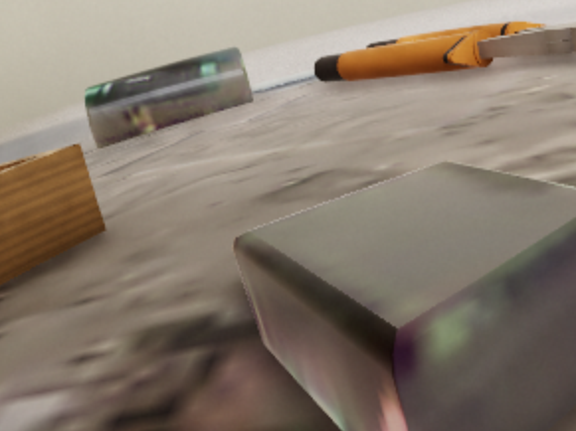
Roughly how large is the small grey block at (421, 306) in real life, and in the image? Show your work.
Physical span ≈ 3.5 cm
Opposite edges: (316, 401), (558, 183)
Span in pixels = sqrt((558 - 316)^2 + (401 - 183)^2) = 326 px
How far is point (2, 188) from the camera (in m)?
0.159
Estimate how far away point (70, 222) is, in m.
0.177
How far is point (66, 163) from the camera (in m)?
0.176
